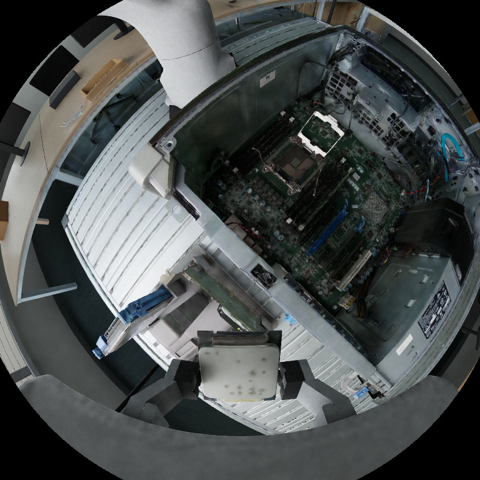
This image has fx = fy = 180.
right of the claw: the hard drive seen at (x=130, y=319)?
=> nope
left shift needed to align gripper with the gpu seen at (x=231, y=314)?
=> yep
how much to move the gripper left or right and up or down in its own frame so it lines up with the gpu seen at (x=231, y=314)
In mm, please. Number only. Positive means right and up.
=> [-11, -52]
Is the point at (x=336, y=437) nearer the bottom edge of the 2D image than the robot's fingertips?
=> yep
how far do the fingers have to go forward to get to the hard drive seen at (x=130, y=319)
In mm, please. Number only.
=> 83
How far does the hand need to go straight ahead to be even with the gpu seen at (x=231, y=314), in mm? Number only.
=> 139
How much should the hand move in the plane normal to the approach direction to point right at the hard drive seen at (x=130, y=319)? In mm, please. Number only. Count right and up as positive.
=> [-126, -34]
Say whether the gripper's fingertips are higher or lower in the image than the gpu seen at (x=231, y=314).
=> lower
